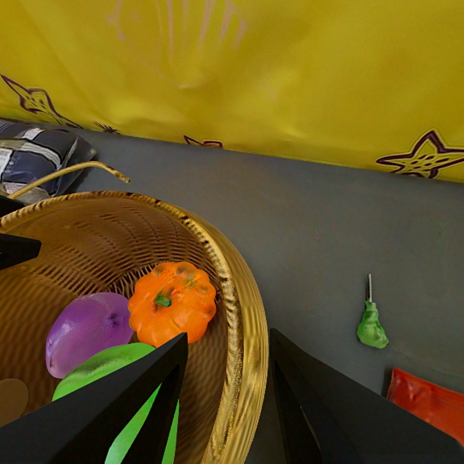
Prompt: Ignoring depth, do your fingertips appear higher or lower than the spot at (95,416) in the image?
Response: Higher

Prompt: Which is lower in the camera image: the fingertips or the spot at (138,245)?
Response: The fingertips

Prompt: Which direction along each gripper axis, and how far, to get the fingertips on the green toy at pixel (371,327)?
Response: Right by 13.9 centimetres, down by 5.4 centimetres and forward by 8.8 centimetres

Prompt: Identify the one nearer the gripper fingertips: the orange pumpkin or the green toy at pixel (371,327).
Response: The orange pumpkin

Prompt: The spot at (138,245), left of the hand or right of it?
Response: Left

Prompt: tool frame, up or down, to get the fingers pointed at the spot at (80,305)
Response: Down

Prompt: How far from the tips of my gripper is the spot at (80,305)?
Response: 16.4 centimetres

